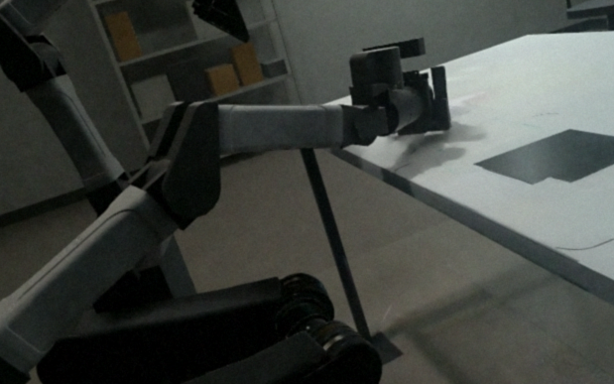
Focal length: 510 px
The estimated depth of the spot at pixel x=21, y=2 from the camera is 81 cm.
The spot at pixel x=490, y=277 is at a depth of 171 cm.
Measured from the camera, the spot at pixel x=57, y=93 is 86 cm away.
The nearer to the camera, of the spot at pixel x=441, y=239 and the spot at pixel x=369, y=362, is the spot at pixel x=369, y=362.
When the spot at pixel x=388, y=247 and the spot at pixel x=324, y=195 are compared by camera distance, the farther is the spot at pixel x=388, y=247.
